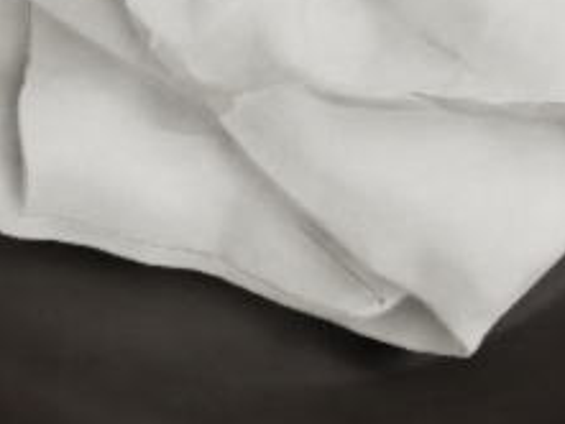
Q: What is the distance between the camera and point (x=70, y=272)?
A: around 26.7 cm
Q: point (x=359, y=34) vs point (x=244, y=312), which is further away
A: point (x=244, y=312)
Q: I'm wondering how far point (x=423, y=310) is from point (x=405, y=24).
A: around 6.5 cm
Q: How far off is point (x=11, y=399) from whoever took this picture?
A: around 24.0 cm
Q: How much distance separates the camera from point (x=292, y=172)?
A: around 23.7 cm
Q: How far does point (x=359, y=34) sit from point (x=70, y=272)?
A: around 9.5 cm
